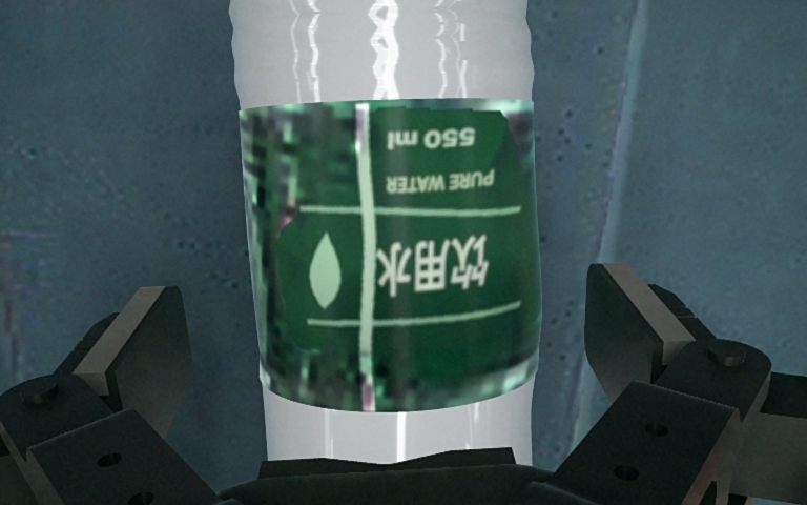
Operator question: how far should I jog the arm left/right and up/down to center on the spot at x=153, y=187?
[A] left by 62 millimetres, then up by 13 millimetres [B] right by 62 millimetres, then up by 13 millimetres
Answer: A
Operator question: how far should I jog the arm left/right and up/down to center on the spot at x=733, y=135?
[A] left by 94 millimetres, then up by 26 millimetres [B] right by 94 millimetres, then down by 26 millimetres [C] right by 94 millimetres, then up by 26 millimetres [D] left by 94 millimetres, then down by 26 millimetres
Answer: C
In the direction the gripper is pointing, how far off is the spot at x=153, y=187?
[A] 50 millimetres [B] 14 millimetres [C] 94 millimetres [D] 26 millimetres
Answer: A
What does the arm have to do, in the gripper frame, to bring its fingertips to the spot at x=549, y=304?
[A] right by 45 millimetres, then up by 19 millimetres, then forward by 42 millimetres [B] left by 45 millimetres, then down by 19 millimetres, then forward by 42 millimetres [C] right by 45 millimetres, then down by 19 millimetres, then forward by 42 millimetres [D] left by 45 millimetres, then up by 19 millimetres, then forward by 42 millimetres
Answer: C
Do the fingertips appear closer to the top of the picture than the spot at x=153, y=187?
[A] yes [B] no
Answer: B
